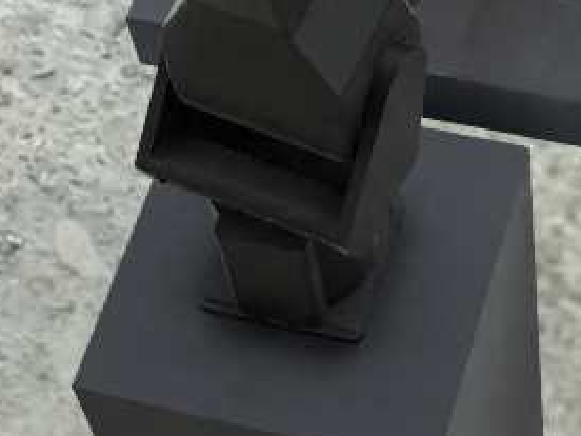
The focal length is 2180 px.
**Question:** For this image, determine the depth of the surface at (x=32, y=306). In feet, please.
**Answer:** 5.4 ft.

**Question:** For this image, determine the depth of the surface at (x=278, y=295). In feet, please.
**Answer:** 2.6 ft.

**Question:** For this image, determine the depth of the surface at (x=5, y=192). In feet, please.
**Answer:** 5.6 ft.

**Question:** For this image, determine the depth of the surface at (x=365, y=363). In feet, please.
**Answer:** 2.6 ft.

